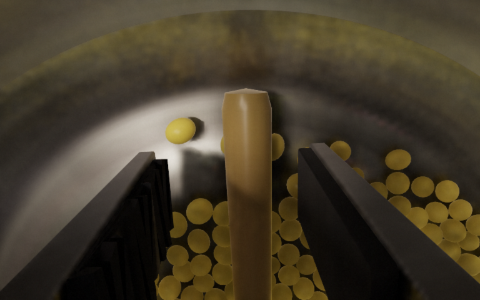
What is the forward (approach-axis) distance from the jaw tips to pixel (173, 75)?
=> 1.5 cm.
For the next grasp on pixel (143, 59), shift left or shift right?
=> Left.
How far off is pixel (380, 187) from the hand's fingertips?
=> 4.4 cm.
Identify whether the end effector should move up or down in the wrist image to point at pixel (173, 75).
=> Up.
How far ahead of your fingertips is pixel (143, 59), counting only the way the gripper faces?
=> 1.1 cm.
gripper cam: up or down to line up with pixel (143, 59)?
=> Up.
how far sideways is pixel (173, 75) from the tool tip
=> Left 1.6 cm.
